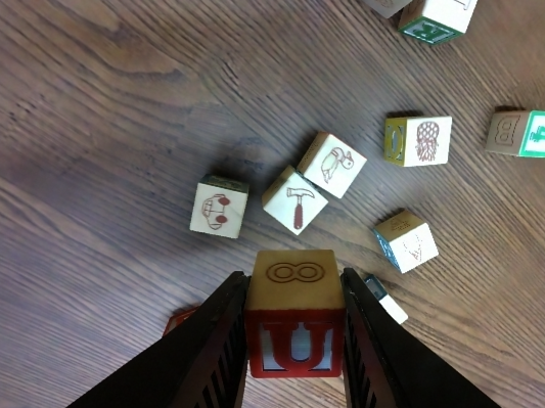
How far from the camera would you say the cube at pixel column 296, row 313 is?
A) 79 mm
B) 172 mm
A
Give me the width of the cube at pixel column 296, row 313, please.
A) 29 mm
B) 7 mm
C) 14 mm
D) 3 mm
A
